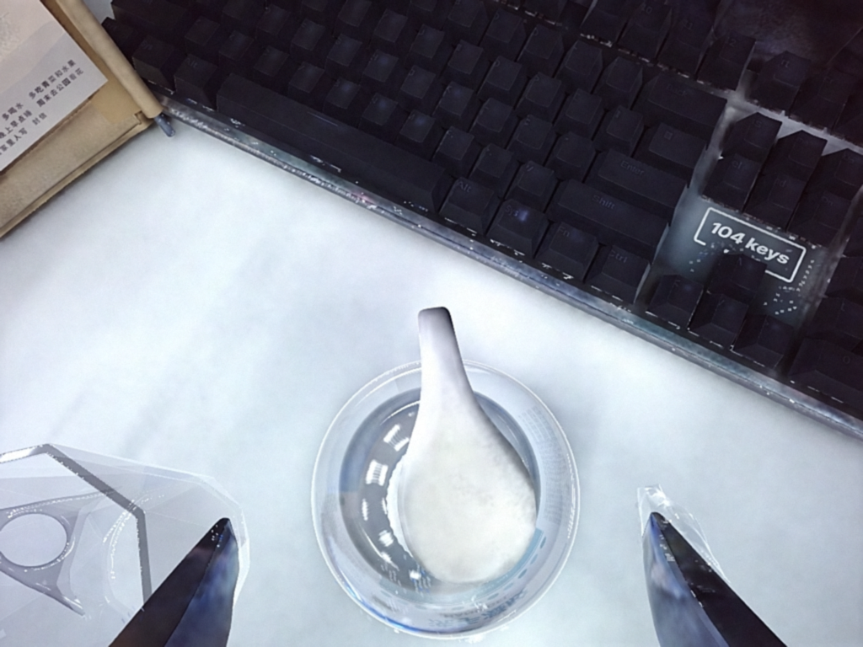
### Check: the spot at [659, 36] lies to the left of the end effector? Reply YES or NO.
NO.

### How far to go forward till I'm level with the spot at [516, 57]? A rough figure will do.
21 centimetres forward.

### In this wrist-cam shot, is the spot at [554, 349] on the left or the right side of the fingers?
Right, that's it.

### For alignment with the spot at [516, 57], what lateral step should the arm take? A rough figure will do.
Maybe 4 centimetres right.

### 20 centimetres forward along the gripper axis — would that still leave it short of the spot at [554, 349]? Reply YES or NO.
NO.

